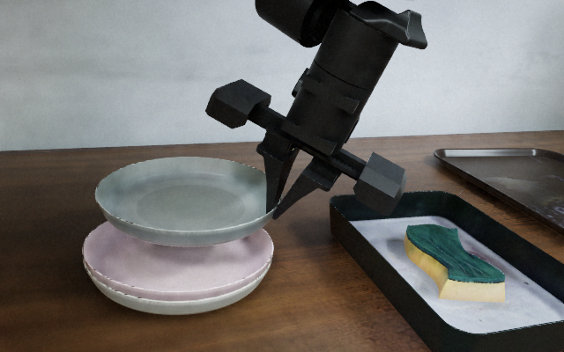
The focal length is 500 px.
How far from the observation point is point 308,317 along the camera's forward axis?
455mm

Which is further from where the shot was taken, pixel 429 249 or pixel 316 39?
pixel 429 249

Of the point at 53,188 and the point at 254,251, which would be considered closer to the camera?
the point at 254,251

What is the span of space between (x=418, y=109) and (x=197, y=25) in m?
0.506

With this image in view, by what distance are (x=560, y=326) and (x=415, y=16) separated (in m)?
0.280

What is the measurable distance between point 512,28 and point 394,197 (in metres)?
0.861

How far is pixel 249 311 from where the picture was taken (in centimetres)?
45.4

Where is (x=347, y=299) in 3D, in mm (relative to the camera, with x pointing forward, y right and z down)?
(487, 64, 121)

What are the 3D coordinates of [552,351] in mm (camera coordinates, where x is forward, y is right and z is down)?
(432, 234, 152)

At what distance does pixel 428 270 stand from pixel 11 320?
1.293 feet

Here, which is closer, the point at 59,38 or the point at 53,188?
the point at 53,188

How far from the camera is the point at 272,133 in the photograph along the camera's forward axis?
43.5 centimetres

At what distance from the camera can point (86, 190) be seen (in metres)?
0.665

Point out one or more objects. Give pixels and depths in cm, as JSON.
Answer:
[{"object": "cream-white plate", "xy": [197, 306], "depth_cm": 42.7}, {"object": "dark brown tray", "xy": [541, 200], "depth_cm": 78.3}, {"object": "pale grey plate", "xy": [169, 204], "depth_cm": 51.4}]

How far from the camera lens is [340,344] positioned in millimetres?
424

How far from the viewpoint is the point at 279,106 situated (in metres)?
0.934

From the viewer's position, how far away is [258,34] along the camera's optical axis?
867 mm

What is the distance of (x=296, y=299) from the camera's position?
47.9cm
